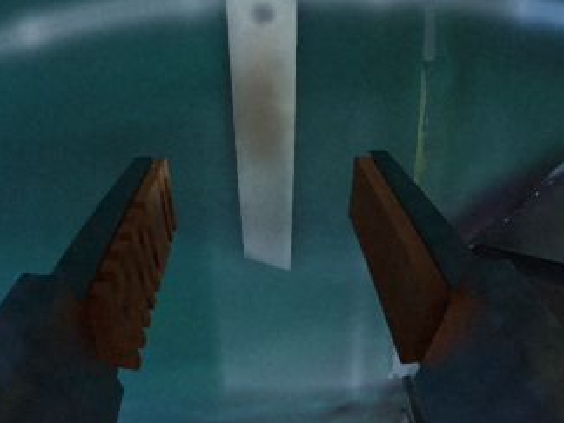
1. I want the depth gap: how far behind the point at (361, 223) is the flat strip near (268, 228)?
5.4cm
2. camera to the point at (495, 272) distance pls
3.5cm
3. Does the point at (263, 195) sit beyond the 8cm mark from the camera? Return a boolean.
true
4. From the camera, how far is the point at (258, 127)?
10.3cm
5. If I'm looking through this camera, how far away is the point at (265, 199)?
11.6cm
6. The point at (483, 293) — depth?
3.3cm
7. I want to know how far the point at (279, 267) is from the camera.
13.2cm
